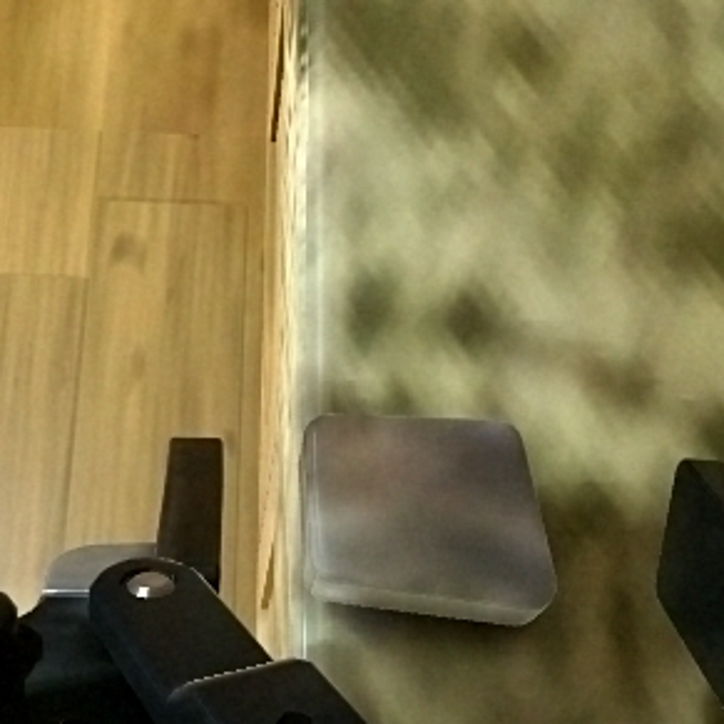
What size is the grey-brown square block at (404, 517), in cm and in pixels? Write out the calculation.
True size ≈ 3.6 cm
Opposite edges: (301, 514), (542, 523)
Apparent size = sqrt((542 - 301)^2 + (523 - 514)^2) = 241 px
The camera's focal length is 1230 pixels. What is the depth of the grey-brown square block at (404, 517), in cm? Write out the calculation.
Depth = focal length * true size / apparent size = 1230 * 3.6 / 241 = 18.4 cm
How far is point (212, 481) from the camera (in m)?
0.15
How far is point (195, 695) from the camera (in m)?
0.10
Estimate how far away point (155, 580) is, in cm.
12.1
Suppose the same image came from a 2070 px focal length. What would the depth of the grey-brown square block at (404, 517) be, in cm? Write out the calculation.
Depth = focal length * true size / apparent size = 2070 * 3.6 / 241 = 30.9 cm
